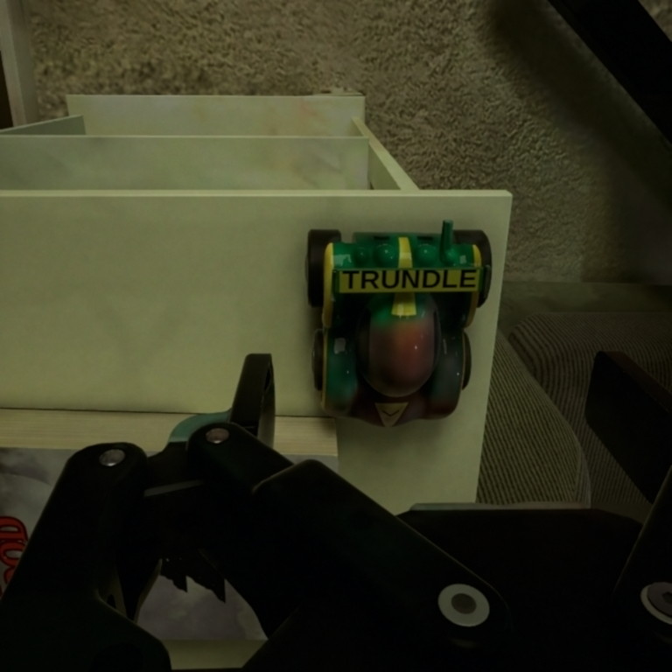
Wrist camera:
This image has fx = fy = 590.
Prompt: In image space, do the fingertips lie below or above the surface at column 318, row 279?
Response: Below.

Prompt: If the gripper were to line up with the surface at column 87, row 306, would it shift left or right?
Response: Left.

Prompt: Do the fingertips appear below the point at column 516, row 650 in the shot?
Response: No.

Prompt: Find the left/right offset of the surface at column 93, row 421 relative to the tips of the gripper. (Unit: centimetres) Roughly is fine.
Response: Left by 13 cm.

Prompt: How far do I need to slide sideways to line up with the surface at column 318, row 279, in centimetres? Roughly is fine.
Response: Left by 3 cm.

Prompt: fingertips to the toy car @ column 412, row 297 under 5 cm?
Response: Yes.

